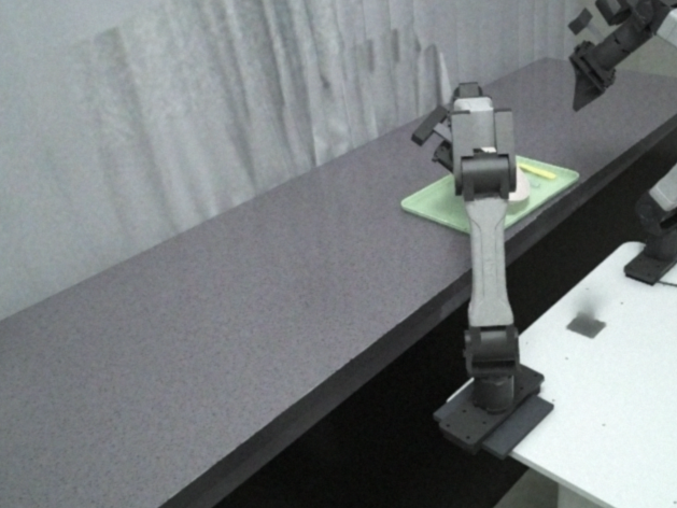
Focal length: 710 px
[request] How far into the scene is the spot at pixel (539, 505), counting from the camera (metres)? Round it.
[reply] 1.9 metres
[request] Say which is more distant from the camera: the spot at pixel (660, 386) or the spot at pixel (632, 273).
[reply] the spot at pixel (632, 273)
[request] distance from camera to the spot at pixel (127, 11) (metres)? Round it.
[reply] 1.4 metres
